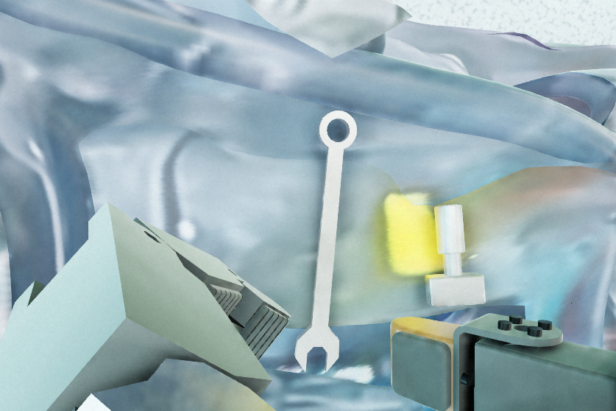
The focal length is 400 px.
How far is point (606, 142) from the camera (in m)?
0.17
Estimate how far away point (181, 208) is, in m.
0.16
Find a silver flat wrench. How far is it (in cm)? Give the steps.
Position in the image: (325, 253)
Opposite edges: (317, 346), (336, 110)
Apparent size = sqrt((336 - 317)^2 + (346 - 110)^2) = 237 px
True size: about 9.8 cm
Distance = focal length * true size / apparent size = 400 * 9.8 / 237 = 16.5 cm
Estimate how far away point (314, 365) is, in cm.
19.7
